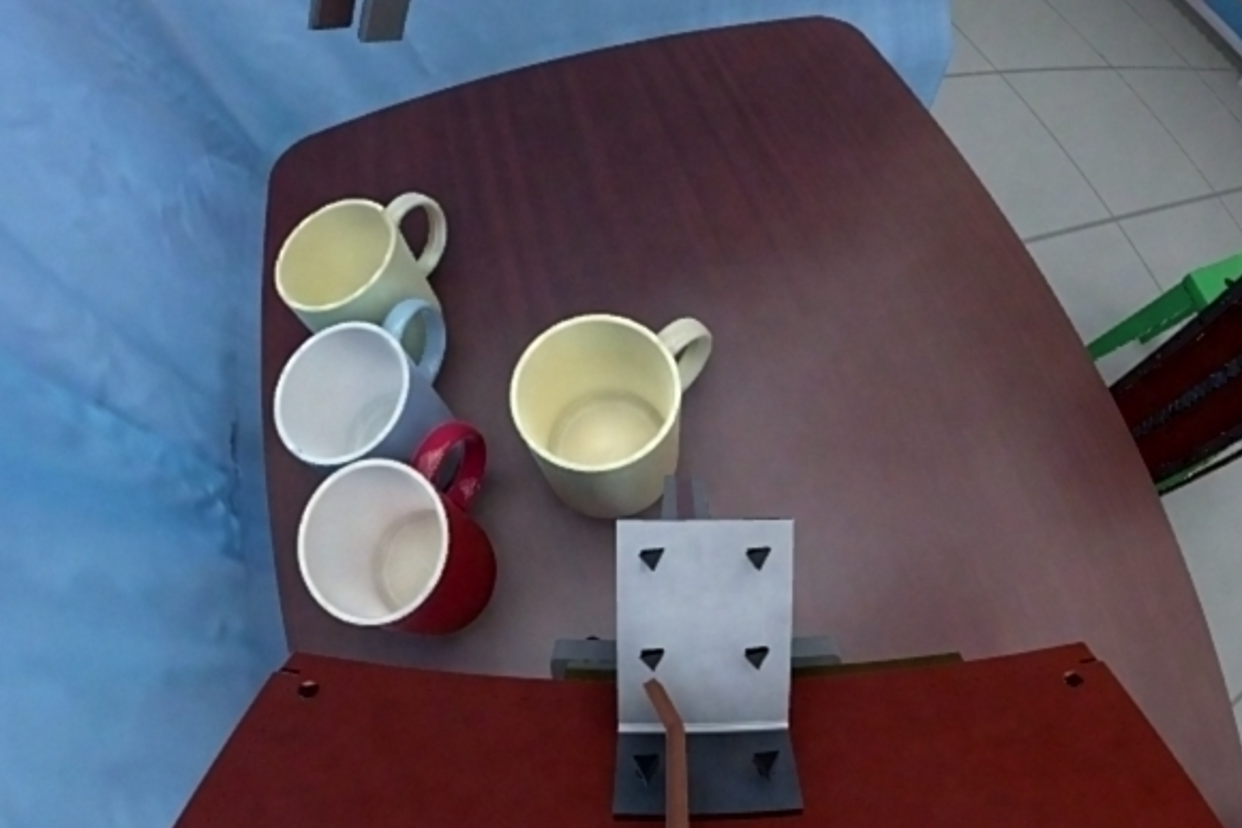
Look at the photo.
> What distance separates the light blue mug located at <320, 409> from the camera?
It's about 13.6 in away.
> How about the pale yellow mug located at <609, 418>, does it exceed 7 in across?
No.
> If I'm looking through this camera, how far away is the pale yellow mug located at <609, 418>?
15.5 in or so.
